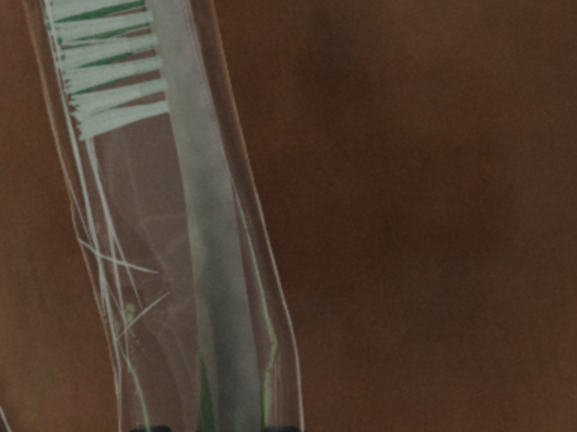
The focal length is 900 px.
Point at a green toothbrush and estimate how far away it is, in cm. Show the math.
Position in the image: (149, 207)
Edges: (57, 148), (235, 107)
Span in the image = √((235 − 57)² + (148 − 107)²) = 183 px
Physical span ≈ 1.9 cm
Depth = focal length × physical span ÷ span in the image = 900 × 1.9 ÷ 183 = 9.3 cm
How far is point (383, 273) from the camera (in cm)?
14.2
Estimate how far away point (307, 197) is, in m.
0.14
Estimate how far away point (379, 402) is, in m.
0.14
